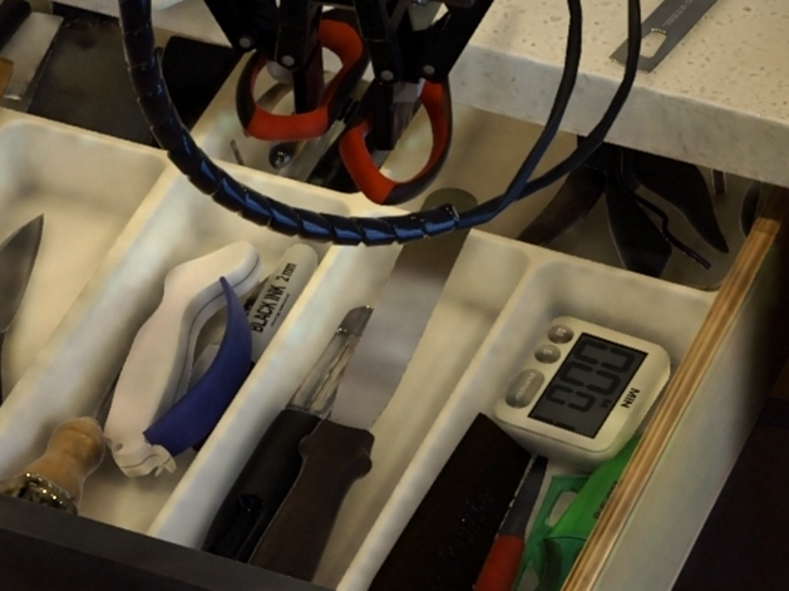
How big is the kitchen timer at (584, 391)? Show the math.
True size ≈ 6.4 cm
Edges: (528, 355), (637, 426)
Apparent size = √((637 − 528)² + (426 − 355)²) = 130 px
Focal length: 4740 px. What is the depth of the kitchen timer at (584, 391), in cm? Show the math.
Distance = focal length × true size / apparent size = 4740 × 6.4 / 130 = 233.4 cm
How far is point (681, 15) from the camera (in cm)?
217.9
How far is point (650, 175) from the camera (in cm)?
227.3
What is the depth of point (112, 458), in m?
2.198
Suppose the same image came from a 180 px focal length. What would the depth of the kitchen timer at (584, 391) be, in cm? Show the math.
Distance = focal length × true size / apparent size = 180 × 6.4 / 130 = 8.9 cm
